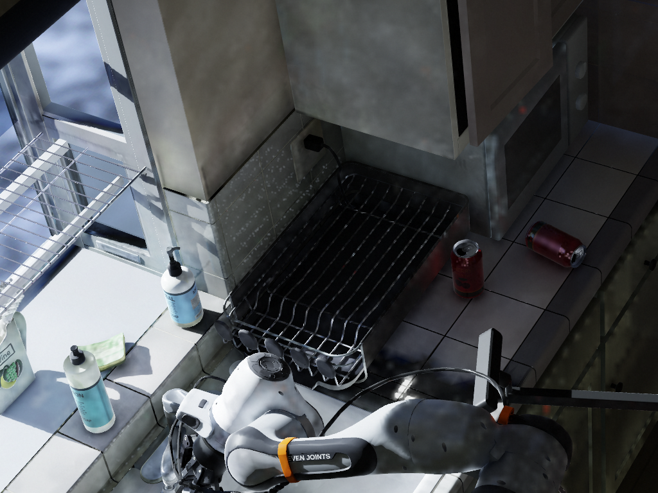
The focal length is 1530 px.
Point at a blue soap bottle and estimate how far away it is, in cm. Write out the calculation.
Location: (86, 375)
Endpoints: (74, 397), (105, 387)
Apparent size = √((105 - 74)² + (397 - 387)²) = 33 px
Real size ≈ 6.2 cm
Depth = focal length · real size / apparent size = 1530 · 6.2 / 33 = 287.5 cm
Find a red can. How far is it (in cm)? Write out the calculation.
Location: (561, 248)
Endpoints: (527, 230), (584, 259)
Apparent size = √((584 - 527)² + (259 - 230)²) = 64 px
Real size ≈ 13.3 cm
Depth = focal length · real size / apparent size = 1530 · 13.3 / 64 = 318.0 cm
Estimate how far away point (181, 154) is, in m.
2.922
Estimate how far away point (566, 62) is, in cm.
333.4
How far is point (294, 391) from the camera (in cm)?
238.4
